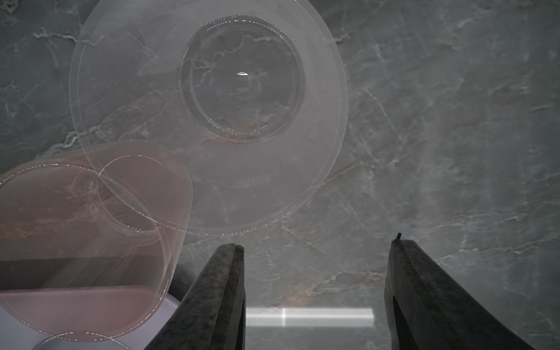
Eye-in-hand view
How far forward is the point at <478, 268>, measured from the fingertips along where the gripper points (inches)? Roughly is fine.
4 inches
Relative to my fingertips, how far to the side is the point at <478, 268> (inches)? Roughly is fine.
right: 4 inches
gripper pushed 5 inches where it points... still short of the point at <258, 270>? Return a boolean.
false
Does reaching the point at <258, 270> mean moving the hand left or right?
left
With a tolerance of 2 inches, is the gripper pointed at the point at <292, 267>? Return a boolean.
false
